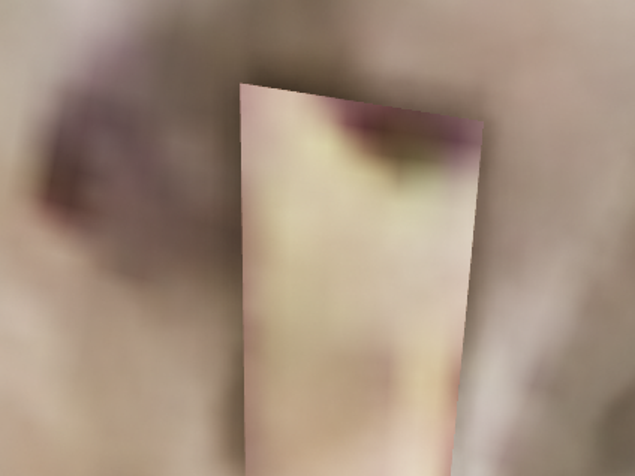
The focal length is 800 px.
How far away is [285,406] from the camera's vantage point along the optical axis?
10.8 centimetres

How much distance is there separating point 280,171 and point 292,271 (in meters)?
0.013

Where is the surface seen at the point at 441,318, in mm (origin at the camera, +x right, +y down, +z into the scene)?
(16, 11, 108)

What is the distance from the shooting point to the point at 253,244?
10.5cm

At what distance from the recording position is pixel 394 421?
109mm

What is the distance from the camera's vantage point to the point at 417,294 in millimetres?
107

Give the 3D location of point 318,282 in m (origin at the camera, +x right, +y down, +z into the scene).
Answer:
(0.000, 0.006, 0.106)

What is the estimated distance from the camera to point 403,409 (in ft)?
0.358

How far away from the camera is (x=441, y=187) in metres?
0.105

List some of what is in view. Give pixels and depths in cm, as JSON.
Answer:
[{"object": "beige rectangular block", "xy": [330, 351], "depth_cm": 10.8}]

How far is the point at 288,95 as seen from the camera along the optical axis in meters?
0.103

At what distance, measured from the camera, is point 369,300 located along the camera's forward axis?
0.351 ft

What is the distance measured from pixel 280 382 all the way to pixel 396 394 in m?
0.016
